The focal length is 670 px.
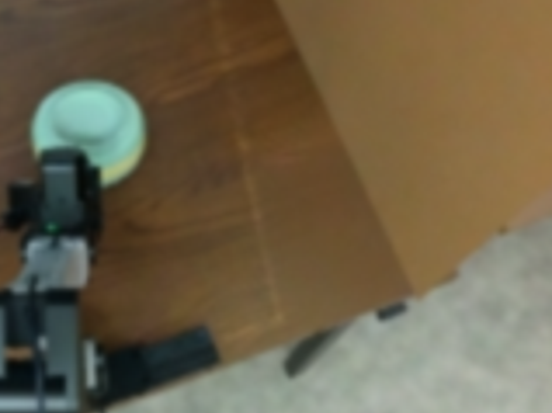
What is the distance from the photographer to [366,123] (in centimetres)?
107.0

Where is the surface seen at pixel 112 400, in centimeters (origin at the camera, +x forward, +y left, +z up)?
(87.5, 23.0, -27.0)

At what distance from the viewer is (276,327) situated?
1004 mm

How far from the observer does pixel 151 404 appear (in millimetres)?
1623

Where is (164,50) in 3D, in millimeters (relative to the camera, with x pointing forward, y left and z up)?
(1196, 207, 265)

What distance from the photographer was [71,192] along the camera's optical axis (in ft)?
2.510

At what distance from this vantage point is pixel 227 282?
3.357ft

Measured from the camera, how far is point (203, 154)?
1116 mm

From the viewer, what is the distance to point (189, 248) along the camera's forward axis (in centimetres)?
103.8

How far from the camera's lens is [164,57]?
3.902 feet

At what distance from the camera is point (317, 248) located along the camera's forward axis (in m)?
1.074
